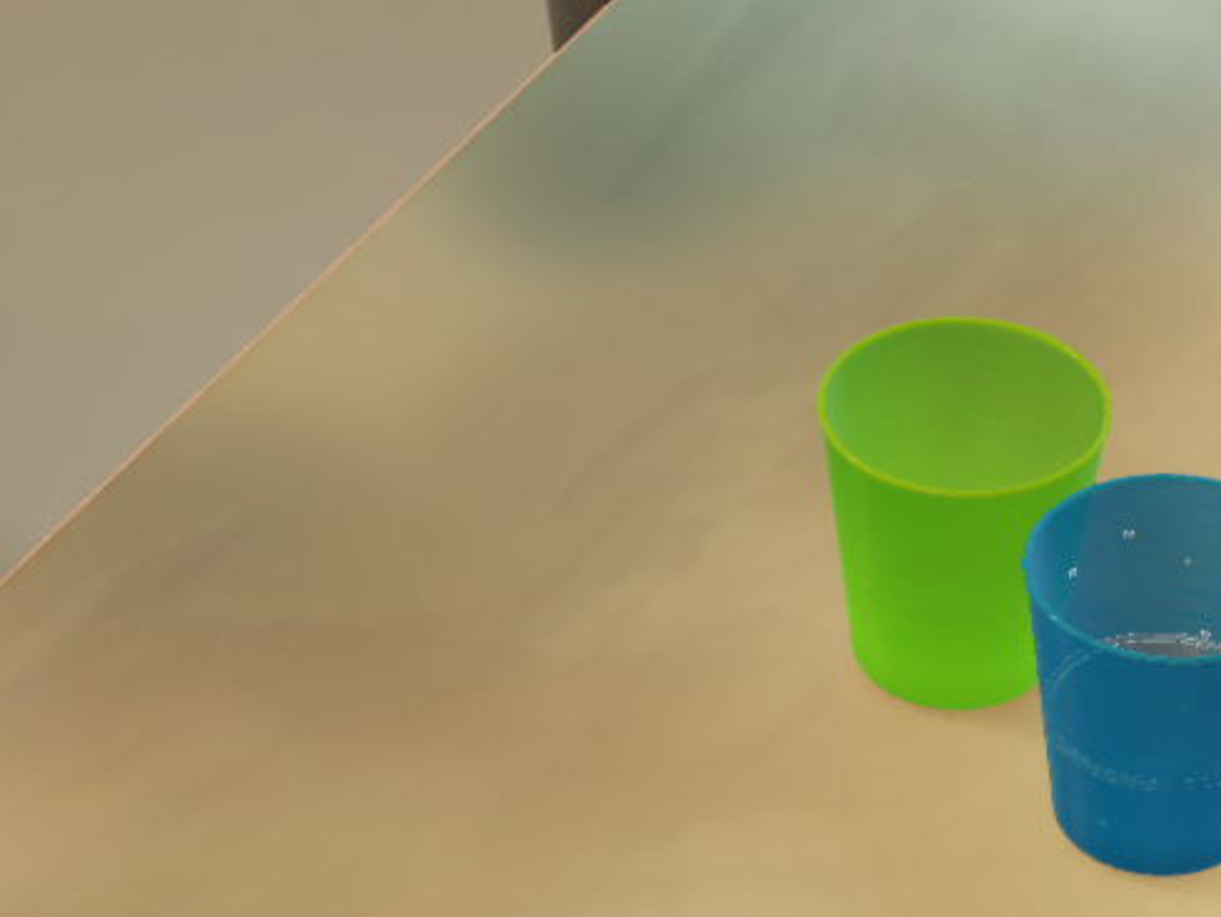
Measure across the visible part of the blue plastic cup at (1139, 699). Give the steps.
True span ≈ 10.0 cm
Endpoints: (1097, 861), (1198, 475)
Span in the image = sqrt((1198 - 1097)^2 + (861 - 475)^2) = 399 px
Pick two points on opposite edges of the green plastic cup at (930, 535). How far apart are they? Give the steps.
True span ≈ 10.0 cm
Endpoints: (890, 692), (987, 319)
Span in the image = sqrt((987 - 890)^2 + (692 - 319)^2) = 385 px
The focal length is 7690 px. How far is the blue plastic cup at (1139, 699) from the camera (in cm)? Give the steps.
Depth = focal length * true span / span in the image = 7690 * 10.0 / 399 = 192.7 cm
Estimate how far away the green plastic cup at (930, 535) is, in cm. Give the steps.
Depth = focal length * true span / span in the image = 7690 * 10.0 / 385 = 199.7 cm
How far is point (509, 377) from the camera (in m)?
2.096
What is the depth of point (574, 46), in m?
2.220
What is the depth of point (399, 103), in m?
3.465
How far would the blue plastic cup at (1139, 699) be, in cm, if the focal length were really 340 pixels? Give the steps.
Depth = focal length * true span / span in the image = 340 * 10.0 / 399 = 8.5 cm
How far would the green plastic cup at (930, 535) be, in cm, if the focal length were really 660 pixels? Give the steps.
Depth = focal length * true span / span in the image = 660 * 10.0 / 385 = 17.1 cm
